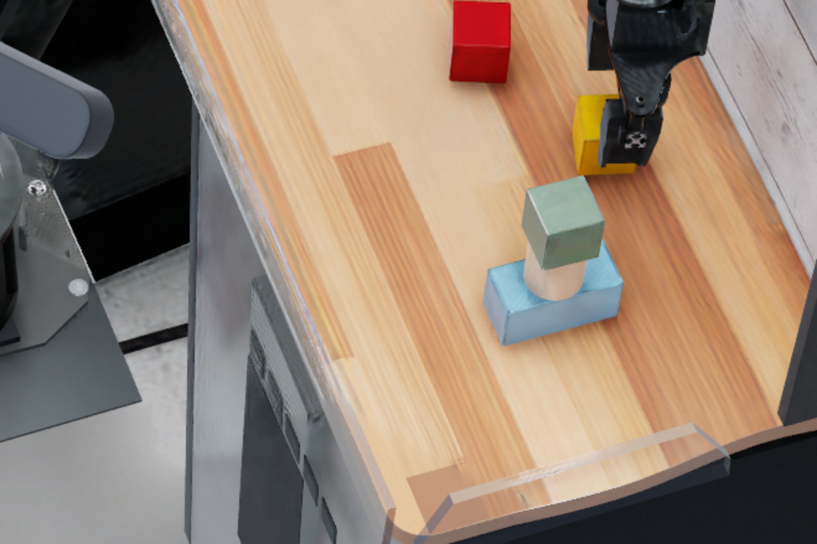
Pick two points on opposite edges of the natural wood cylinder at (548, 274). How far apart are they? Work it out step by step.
Real span ≈ 2.9 cm
Opposite edges: (524, 266), (581, 285)
Span in pixels = √((581 − 524)² + (285 − 266)²) = 60 px
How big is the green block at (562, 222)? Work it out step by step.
Real span ≈ 4.0 cm
Opposite edges: (552, 182), (573, 263)
Span in pixels = √((573 − 552)² + (263 − 182)²) = 84 px
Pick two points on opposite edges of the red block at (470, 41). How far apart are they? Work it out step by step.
Real span ≈ 3.2 cm
Opposite edges: (448, 40), (510, 43)
Span in pixels = √((510 − 448)² + (43 − 40)²) = 62 px
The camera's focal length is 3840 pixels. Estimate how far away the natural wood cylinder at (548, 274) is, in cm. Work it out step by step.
Distance = focal length × real span ÷ span in pixels = 3840 × 2.9 ÷ 60 = 185.6 cm
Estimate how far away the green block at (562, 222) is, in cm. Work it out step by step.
Distance = focal length × real span ÷ span in pixels = 3840 × 4.0 ÷ 84 = 182.9 cm
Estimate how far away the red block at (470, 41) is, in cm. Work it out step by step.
Distance = focal length × real span ÷ span in pixels = 3840 × 3.2 ÷ 62 = 198.2 cm
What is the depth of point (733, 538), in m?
1.922
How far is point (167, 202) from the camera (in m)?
2.503
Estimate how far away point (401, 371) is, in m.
1.856
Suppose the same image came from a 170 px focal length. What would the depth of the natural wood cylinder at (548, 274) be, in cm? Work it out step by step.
Distance = focal length × real span ÷ span in pixels = 170 × 2.9 ÷ 60 = 8.2 cm
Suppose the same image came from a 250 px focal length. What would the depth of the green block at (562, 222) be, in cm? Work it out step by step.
Distance = focal length × real span ÷ span in pixels = 250 × 4.0 ÷ 84 = 11.9 cm
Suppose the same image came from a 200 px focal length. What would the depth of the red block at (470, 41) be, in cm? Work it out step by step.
Distance = focal length × real span ÷ span in pixels = 200 × 3.2 ÷ 62 = 10.3 cm
